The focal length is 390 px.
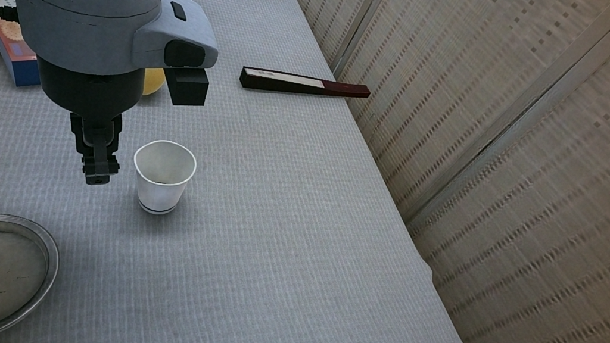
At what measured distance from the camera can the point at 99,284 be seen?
45.1cm

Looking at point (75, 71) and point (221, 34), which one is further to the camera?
point (221, 34)

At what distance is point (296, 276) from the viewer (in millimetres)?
558

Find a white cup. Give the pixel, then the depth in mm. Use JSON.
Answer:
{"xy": [173, 171], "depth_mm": 546}

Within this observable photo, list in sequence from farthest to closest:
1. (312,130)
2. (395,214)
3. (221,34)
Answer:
(221,34) > (312,130) > (395,214)

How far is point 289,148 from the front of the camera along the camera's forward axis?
721 mm

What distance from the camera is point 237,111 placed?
0.731 m

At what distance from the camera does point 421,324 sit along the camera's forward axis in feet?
1.926

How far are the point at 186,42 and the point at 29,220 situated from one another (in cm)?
30.1

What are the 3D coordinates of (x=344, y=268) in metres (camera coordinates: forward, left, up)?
(0.597, -0.061, -0.151)

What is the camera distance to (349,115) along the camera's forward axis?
2.833 ft

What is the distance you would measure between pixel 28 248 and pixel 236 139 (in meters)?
0.348

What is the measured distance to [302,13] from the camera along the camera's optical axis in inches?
42.83

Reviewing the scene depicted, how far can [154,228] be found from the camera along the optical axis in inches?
20.49

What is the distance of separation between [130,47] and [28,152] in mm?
366

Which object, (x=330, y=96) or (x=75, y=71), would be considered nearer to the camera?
(x=75, y=71)

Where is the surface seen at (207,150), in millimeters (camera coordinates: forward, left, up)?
(642, 163, 35)

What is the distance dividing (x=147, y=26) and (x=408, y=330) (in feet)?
1.728
